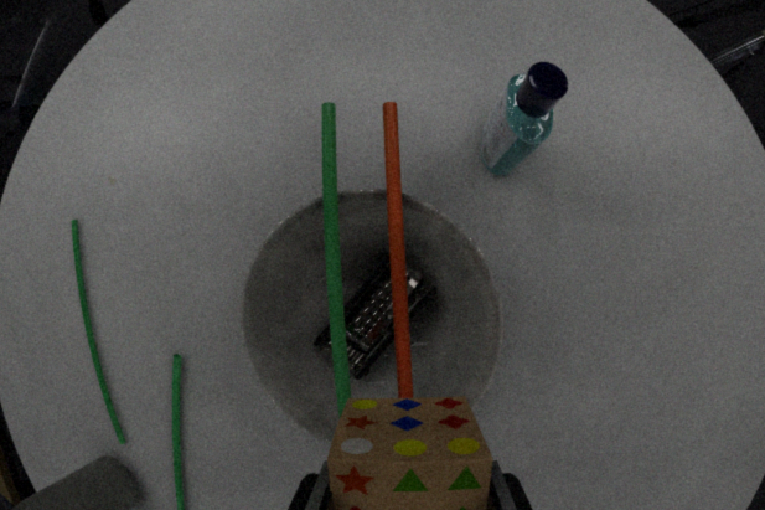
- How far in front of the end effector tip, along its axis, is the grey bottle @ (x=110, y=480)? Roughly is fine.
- 11 centimeters from the fingertips.
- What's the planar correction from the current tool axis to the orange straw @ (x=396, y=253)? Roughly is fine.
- The gripper should go 1 centimeter to the left and 9 centimeters up.
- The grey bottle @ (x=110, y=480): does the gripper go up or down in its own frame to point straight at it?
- It's down.
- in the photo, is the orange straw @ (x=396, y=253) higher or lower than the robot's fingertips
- In the photo, the orange straw @ (x=396, y=253) appears higher than the robot's fingertips.
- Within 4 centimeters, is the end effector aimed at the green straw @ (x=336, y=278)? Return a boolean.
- False
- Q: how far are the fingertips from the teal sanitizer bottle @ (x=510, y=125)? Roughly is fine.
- Estimated at 19 centimeters.
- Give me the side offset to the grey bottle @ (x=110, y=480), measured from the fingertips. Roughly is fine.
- 31 centimeters to the left.
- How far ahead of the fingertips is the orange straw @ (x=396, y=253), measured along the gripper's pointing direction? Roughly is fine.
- It's 6 centimeters.
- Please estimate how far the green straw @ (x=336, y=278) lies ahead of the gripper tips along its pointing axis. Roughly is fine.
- 6 centimeters along the approach axis.
